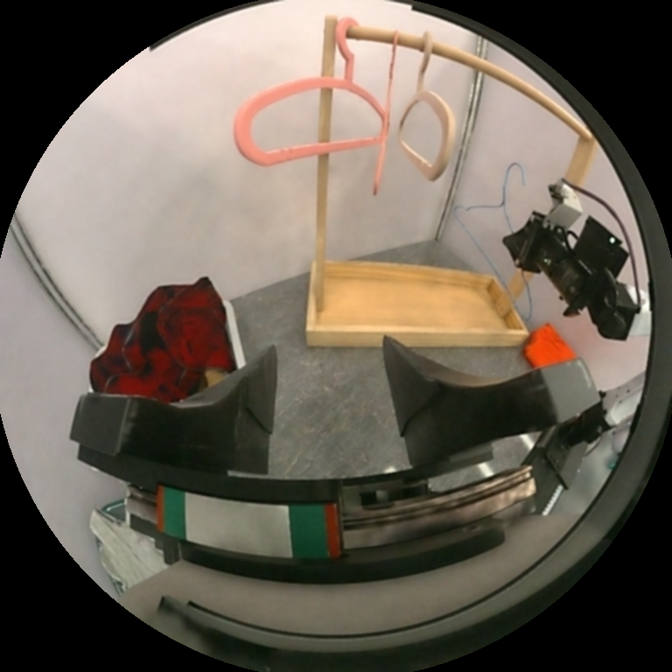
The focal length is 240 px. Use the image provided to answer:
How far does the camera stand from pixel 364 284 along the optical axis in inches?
24.33

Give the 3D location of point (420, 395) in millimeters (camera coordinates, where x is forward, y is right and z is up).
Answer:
(89, 34, -24)

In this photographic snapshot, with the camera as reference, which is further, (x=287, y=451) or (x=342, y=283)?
(x=342, y=283)

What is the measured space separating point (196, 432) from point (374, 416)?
0.389 metres

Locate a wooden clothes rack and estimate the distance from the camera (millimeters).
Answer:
(430, 319), 554 millimeters

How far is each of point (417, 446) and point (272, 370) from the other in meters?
0.091

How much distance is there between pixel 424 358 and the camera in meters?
0.103

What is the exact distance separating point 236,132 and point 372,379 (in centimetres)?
43.6

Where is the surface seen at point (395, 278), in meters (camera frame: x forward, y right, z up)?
(0.630, 0.163, 0.158)

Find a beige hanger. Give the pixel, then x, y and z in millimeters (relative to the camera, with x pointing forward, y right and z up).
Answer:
[445, 121], at (118, 86, 169)

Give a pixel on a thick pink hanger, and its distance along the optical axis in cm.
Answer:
(274, 94), 12.8 cm

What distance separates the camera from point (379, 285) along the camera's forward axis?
24.38 inches

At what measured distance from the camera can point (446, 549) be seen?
0.065 ft

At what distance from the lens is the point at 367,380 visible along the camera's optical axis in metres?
0.453

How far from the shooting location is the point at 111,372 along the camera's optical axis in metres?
0.319

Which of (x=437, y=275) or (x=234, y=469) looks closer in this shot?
(x=234, y=469)

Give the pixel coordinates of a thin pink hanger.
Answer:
[385, 126]

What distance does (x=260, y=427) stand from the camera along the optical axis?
10.9 centimetres

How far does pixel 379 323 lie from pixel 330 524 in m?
0.526

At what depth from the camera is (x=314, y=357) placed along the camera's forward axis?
47.9 cm

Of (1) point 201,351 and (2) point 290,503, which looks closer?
(2) point 290,503
